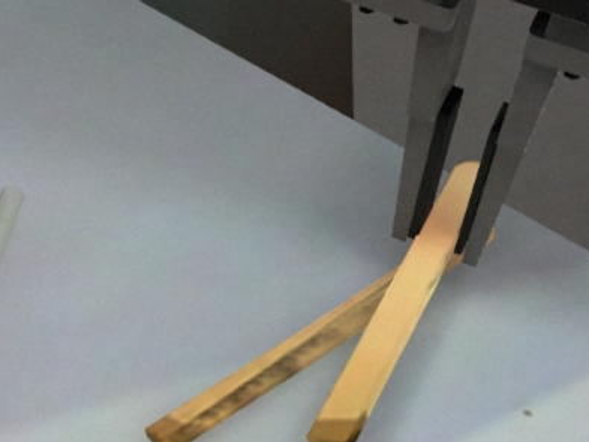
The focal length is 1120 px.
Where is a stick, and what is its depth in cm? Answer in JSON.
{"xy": [448, 209], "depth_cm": 31.0}
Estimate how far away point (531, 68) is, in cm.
24.7
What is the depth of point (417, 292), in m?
0.288
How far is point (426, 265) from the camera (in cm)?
29.5
